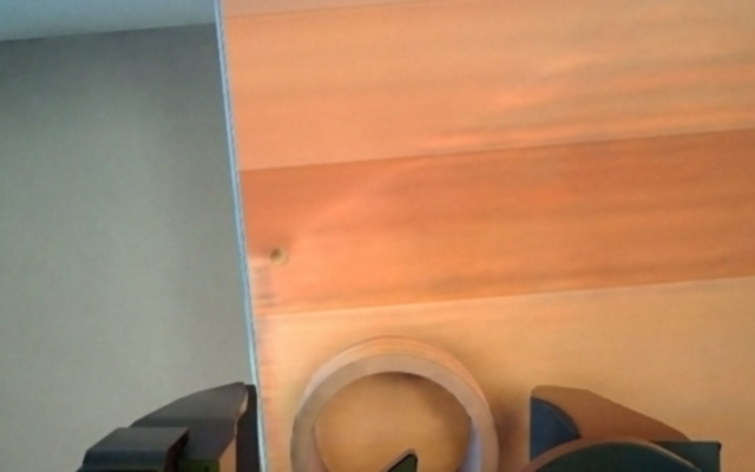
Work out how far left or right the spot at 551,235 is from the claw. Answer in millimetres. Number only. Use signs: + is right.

+33

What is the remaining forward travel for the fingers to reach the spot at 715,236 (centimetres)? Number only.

0.9

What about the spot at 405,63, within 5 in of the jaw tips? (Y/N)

Y

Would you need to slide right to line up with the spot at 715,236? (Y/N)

Y

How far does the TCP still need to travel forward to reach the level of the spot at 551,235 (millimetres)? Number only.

9

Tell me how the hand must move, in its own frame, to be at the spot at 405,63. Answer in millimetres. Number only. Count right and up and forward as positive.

+3, +75, +6

